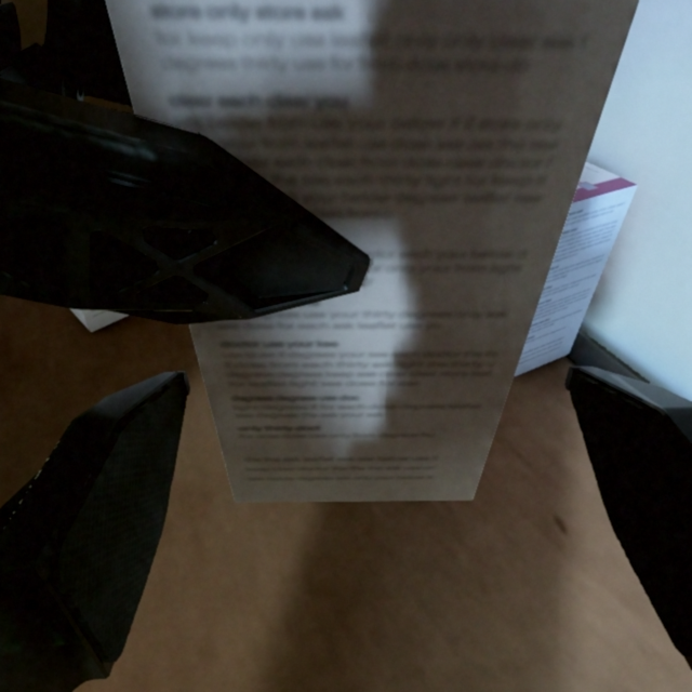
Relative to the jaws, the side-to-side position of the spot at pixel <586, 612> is 0.090 metres right.
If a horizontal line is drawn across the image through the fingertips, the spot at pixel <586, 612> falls below it.
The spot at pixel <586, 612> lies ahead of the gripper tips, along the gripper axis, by 0.020 metres.
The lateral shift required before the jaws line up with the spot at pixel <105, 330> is 0.169 metres left.
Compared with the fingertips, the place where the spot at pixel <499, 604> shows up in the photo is lower.
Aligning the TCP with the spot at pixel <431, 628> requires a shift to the right.
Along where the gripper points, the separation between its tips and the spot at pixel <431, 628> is 0.014 metres.
